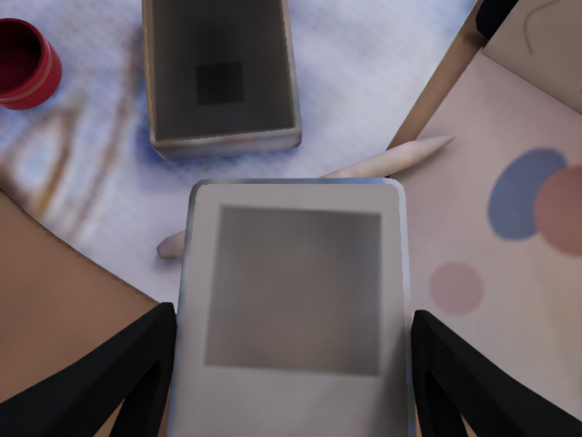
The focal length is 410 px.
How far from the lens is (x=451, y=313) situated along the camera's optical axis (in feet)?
0.586

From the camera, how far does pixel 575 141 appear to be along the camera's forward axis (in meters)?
0.195

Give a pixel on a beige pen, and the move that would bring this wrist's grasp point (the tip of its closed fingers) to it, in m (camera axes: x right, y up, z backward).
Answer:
[369, 166], offset (0.035, 0.052, -0.074)

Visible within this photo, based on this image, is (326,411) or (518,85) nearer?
(326,411)

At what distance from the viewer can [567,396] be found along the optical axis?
0.558 feet

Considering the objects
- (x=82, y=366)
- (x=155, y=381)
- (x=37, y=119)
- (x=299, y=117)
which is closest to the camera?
(x=82, y=366)

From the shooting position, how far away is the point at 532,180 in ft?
0.627

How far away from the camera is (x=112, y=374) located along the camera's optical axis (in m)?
0.074

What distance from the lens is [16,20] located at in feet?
0.646

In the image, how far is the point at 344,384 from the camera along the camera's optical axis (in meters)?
0.106

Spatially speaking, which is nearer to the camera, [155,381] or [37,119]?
[155,381]

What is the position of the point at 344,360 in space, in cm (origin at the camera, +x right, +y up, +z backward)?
(1.4, -3.7, -10.8)

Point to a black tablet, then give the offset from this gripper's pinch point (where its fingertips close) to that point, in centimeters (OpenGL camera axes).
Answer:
(495,16), offset (9.9, 12.6, -8.9)

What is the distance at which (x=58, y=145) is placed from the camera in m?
0.202

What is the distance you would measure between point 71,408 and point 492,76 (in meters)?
0.219

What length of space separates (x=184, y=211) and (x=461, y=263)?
129mm

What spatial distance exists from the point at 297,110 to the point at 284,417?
0.414 feet

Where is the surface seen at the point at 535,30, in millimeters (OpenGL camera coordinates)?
(114, 88, -191)

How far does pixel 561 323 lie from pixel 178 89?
0.198m
